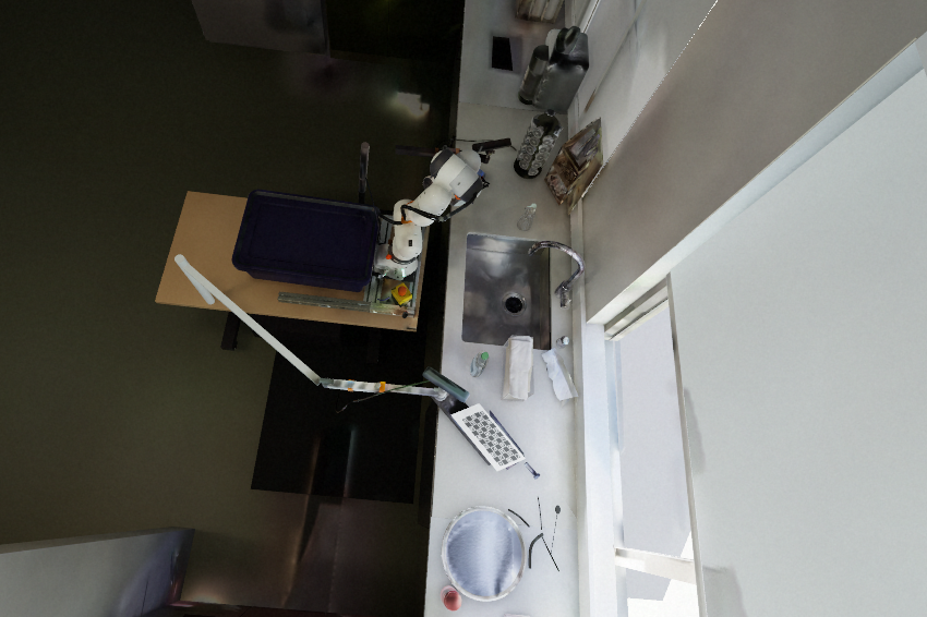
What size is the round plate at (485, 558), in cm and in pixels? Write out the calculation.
Actual size ≈ 33.3 cm
Edge pixels: (451, 521), (516, 586)
Size in pixels = √((516 − 451)² + (586 − 521)²) = 92 px
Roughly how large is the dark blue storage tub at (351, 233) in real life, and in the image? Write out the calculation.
Actual size ≈ 60.7 cm
Edge pixels: (240, 228), (376, 247)
Size in pixels = √((376 − 240)² + (247 − 228)²) = 137 px
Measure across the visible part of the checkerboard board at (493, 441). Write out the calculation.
Actual size ≈ 29.2 cm
Edge pixels: (466, 408), (513, 465)
Size in pixels = √((513 − 466)² + (465 − 408)²) = 74 px
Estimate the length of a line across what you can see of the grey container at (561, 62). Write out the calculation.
Actual size ≈ 43.8 cm
Edge pixels: (539, 108), (579, 28)
Size in pixels = √((579 − 539)² + (108 − 28)²) = 89 px
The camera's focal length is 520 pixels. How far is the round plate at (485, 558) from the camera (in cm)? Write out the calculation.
Distance from the camera = focal length × actual size / size in pixels = 520 × 33.3 / 92 = 188.2 cm
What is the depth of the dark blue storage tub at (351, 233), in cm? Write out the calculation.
Distance from the camera = focal length × actual size / size in pixels = 520 × 60.7 / 137 = 230.4 cm
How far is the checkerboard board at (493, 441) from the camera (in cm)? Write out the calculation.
Distance from the camera = focal length × actual size / size in pixels = 520 × 29.2 / 74 = 205.2 cm
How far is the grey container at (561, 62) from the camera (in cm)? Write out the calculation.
Distance from the camera = focal length × actual size / size in pixels = 520 × 43.8 / 89 = 255.9 cm
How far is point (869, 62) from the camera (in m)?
0.99
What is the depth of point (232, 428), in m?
2.97
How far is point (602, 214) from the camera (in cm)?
225.1
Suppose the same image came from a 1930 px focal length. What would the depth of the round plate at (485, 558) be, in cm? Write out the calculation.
Distance from the camera = focal length × actual size / size in pixels = 1930 × 33.3 / 92 = 698.6 cm
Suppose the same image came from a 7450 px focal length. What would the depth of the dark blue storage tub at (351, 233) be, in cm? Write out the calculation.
Distance from the camera = focal length × actual size / size in pixels = 7450 × 60.7 / 137 = 3300.8 cm
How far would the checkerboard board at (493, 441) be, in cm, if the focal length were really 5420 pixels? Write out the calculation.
Distance from the camera = focal length × actual size / size in pixels = 5420 × 29.2 / 74 = 2138.7 cm
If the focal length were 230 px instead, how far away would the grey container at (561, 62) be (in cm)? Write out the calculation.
Distance from the camera = focal length × actual size / size in pixels = 230 × 43.8 / 89 = 113.2 cm
